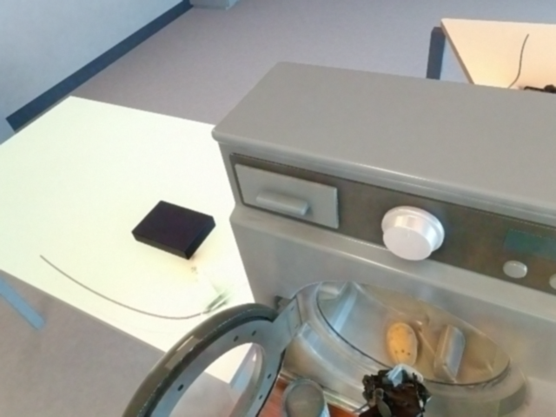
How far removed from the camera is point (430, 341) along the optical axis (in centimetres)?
62.1

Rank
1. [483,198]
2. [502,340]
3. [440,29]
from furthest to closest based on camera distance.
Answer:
[440,29], [502,340], [483,198]

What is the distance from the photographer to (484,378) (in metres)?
0.523

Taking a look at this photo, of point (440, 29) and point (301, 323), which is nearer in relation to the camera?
point (301, 323)

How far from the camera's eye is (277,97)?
0.424m

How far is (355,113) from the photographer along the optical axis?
1.270 feet

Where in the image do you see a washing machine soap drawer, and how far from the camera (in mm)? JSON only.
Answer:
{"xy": [283, 195], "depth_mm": 400}

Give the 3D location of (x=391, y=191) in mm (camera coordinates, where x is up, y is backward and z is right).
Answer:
(13, -341, 90)

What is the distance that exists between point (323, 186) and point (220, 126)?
4.49 inches

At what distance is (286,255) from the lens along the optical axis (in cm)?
45.2

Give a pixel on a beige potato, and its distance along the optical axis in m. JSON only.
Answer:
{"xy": [404, 354], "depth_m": 0.588}

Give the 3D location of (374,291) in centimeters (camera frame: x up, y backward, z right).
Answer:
(-12.5, -65.1, 14.6)

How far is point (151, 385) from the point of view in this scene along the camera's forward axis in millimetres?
387

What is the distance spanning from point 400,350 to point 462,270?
26.5 centimetres

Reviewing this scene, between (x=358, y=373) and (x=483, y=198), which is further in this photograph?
(x=358, y=373)

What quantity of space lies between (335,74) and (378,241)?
0.580 feet

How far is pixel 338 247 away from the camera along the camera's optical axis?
40.9 cm

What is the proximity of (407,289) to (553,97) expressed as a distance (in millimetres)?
206

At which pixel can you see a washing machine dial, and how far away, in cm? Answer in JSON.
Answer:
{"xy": [410, 232], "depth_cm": 33.5}

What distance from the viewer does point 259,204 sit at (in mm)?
429
